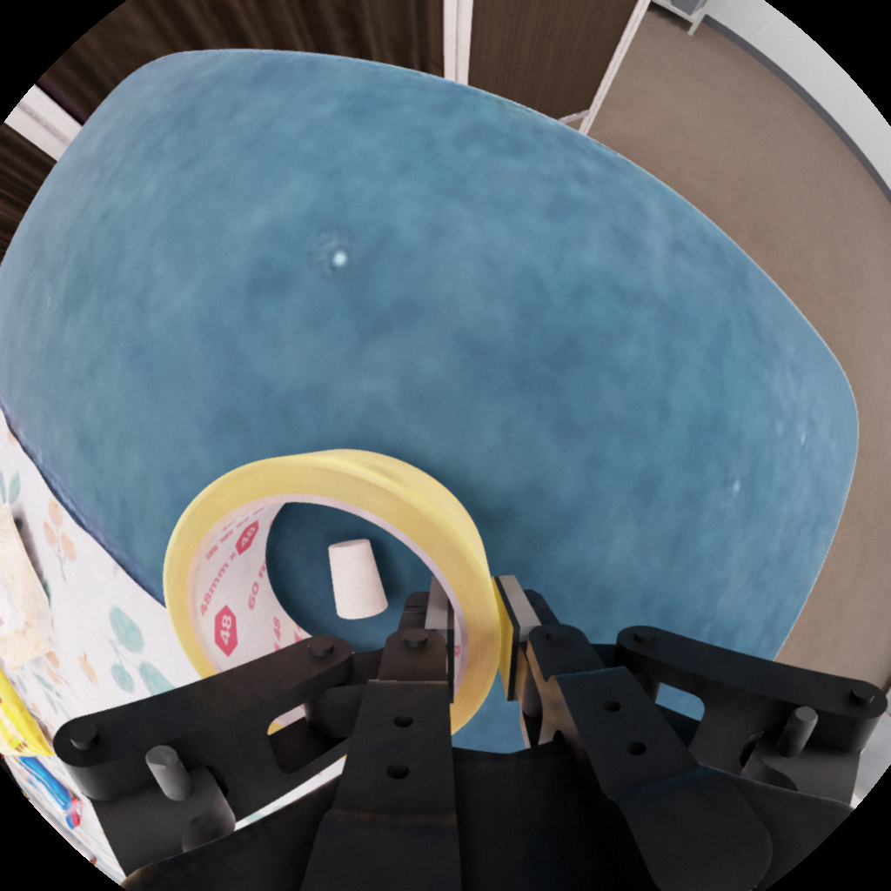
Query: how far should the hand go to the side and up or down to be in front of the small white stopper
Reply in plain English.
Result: Move 41 millimeters left and 8 millimeters up.
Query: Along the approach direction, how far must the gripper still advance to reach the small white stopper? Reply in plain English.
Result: Roughly 23 millimeters.
